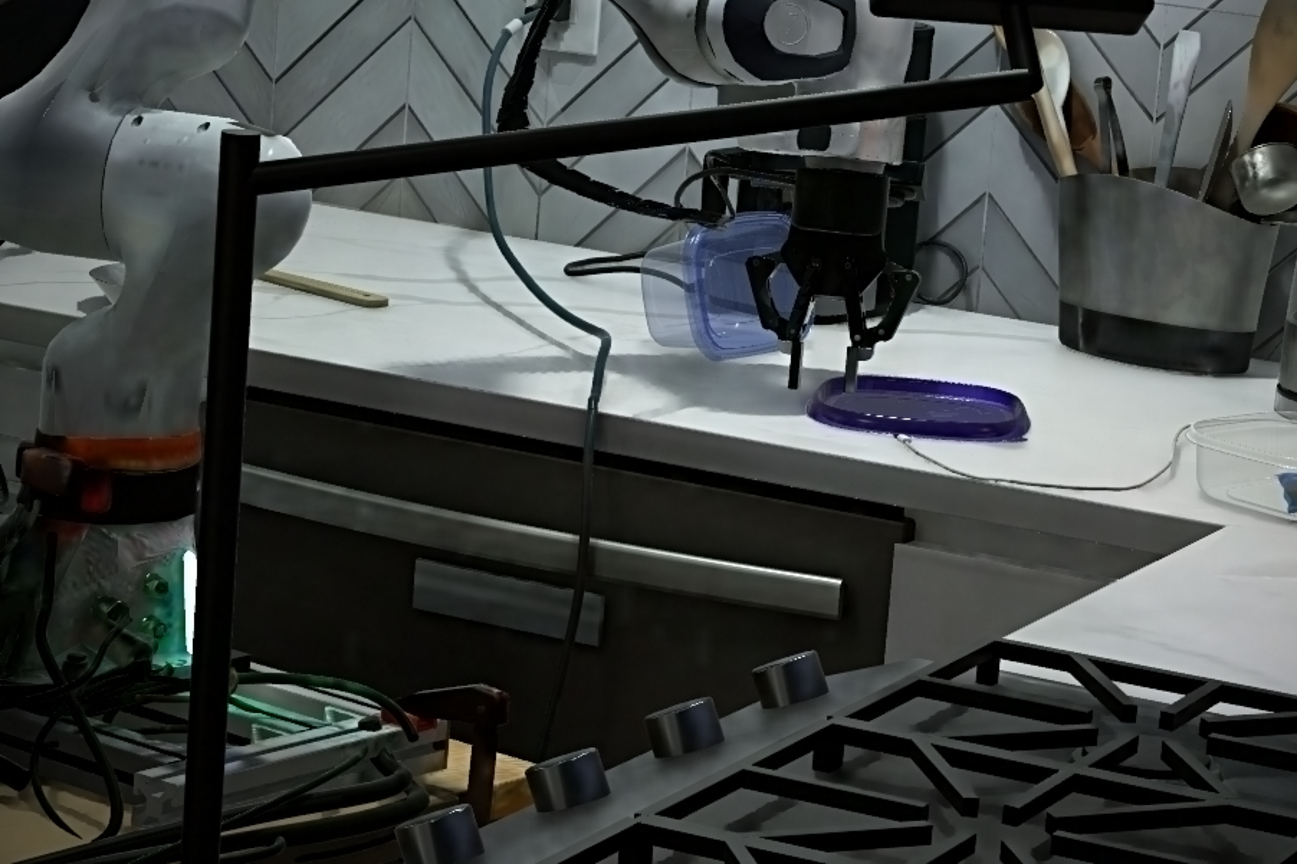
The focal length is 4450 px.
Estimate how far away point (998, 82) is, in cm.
268.8
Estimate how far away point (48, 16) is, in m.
4.15
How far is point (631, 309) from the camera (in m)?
3.83
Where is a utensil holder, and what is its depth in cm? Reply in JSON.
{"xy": [1138, 276], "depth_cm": 374.2}
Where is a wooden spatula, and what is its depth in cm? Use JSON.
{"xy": [1280, 61], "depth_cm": 370.5}
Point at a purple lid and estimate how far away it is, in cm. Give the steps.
Pixel: (982, 408)
Endpoints: (809, 399), (1029, 417)
Span in pixels = sqrt((1029 - 809)^2 + (417 - 399)^2) = 221 px
Physical span: about 17.1 cm
Depth = focal length * physical span / span in pixels = 4450 * 17.1 / 221 = 344.3 cm
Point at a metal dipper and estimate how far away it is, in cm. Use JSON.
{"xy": [1268, 189], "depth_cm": 366.3}
